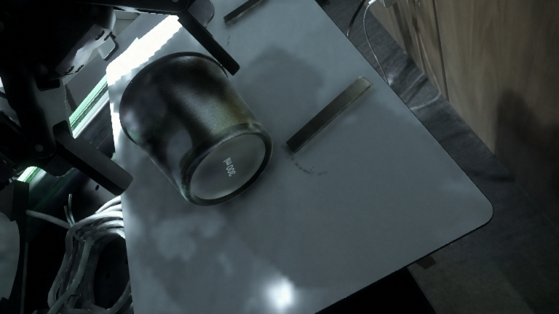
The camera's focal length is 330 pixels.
Q1. Tell me if the steel cup located at (199, 110) would slide into a 3 cm opening without touching the sides. Return JSON.
A1. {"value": false}

Q2. What's the depth of the steel cup located at (199, 110) in this frame in centimetres? Return JSON.
A2. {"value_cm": 16.2}

Q3. Could you tell me how long the steel cup located at (199, 110) is in the real world in centimetres? Return JSON.
A3. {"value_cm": 8.8}

